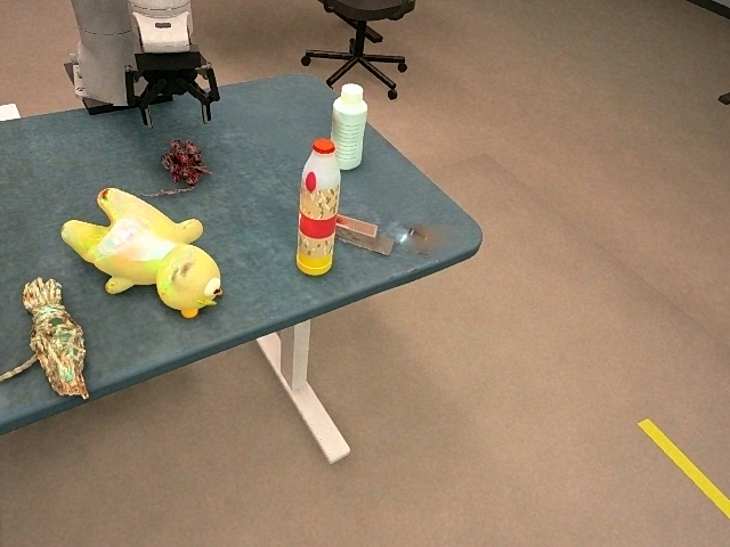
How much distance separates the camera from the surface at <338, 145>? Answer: The camera is 102.4 cm from the surface at <338, 145>.
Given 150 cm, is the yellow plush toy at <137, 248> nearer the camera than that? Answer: Yes
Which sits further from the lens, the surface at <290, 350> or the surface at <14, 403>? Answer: the surface at <290, 350>
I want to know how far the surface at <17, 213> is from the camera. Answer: Roughly 86.7 cm.
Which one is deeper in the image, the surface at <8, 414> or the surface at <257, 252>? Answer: That's the surface at <257, 252>.
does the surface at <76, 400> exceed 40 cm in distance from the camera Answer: Yes
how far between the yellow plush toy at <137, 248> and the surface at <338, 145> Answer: Roughly 44.7 cm.
